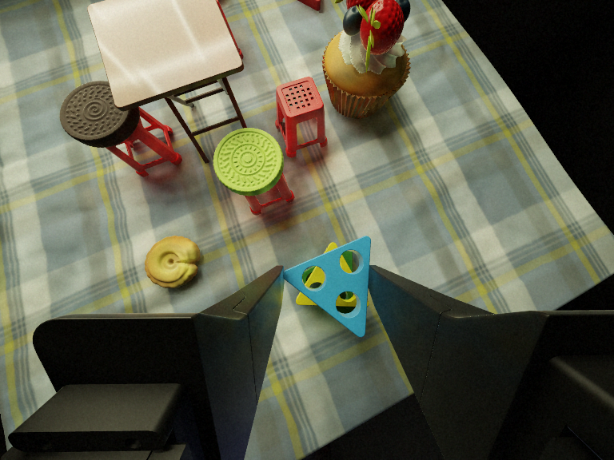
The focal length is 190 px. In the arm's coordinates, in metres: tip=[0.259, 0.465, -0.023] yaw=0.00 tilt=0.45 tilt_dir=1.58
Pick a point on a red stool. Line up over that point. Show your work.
Red stool: at (147, 138)
Going straight down, the gripper lands at: (319, 271)
Offset right in the picture ≈ -0.126 m
Offset up in the picture ≈ 0.097 m
Picture right, in the arm's axes = (cos(yaw), sin(yaw)) = (cos(0.00), sin(0.00)) = (1.000, 0.000)
Picture up, in the arm's axes = (-sin(yaw), cos(yaw)) = (0.000, 1.000)
Move = offset right * picture right + offset up * picture up = -0.126 * (1.000, 0.000) + 0.097 * (0.000, 1.000) = (-0.126, 0.097) m
Target = tip + move = (0.259, 0.465) + (-0.126, 0.097) = (0.133, 0.562) m
Distance to move = sqrt((-0.126)^2 + 0.097^2) = 0.159 m
Lined up already (within 0.02 m)? 0.159 >= 0.02, so no
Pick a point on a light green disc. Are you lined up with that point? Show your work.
Light green disc: at (236, 159)
Going straight down, the gripper lands at: (319, 271)
Offset right in the picture ≈ -0.053 m
Offset up in the picture ≈ 0.071 m
Picture right, in the arm's axes = (cos(yaw), sin(yaw)) = (cos(0.00), sin(0.00)) = (1.000, 0.000)
Picture up, in the arm's axes = (-sin(yaw), cos(yaw)) = (0.000, 1.000)
Move = offset right * picture right + offset up * picture up = -0.053 * (1.000, 0.000) + 0.071 * (0.000, 1.000) = (-0.053, 0.071) m
Target = tip + move = (0.259, 0.465) + (-0.053, 0.071) = (0.206, 0.536) m
Distance to move = sqrt((-0.053)^2 + 0.071^2) = 0.089 m
Lined up (within 0.02 m)? 0.089 >= 0.02, so no
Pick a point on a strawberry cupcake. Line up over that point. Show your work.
Strawberry cupcake: at (367, 57)
Going straight down, the gripper lands at: (319, 271)
Offset right in the picture ≈ 0.029 m
Offset up in the picture ≈ 0.134 m
Picture right, in the arm's axes = (cos(yaw), sin(yaw)) = (cos(0.00), sin(0.00)) = (1.000, 0.000)
Picture up, in the arm's axes = (-sin(yaw), cos(yaw)) = (0.000, 1.000)
Move = offset right * picture right + offset up * picture up = 0.029 * (1.000, 0.000) + 0.134 * (0.000, 1.000) = (0.029, 0.134) m
Target = tip + move = (0.259, 0.465) + (0.029, 0.134) = (0.288, 0.599) m
Distance to move = sqrt(0.029^2 + 0.134^2) = 0.137 m
Lined up already (within 0.02 m)? 0.137 >= 0.02, so no
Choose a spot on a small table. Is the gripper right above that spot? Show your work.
Small table: at (168, 49)
Going straight down, the gripper lands at: (319, 271)
Offset right in the picture ≈ -0.085 m
Offset up in the picture ≈ 0.122 m
Picture right, in the arm's axes = (cos(yaw), sin(yaw)) = (cos(0.00), sin(0.00)) = (1.000, 0.000)
Picture up, in the arm's axes = (-sin(yaw), cos(yaw)) = (0.000, 1.000)
Move = offset right * picture right + offset up * picture up = -0.085 * (1.000, 0.000) + 0.122 * (0.000, 1.000) = (-0.085, 0.122) m
Target = tip + move = (0.259, 0.465) + (-0.085, 0.122) = (0.174, 0.587) m
Distance to move = sqrt((-0.085)^2 + 0.122^2) = 0.149 m
Lined up (within 0.02 m)? 0.149 >= 0.02, so no
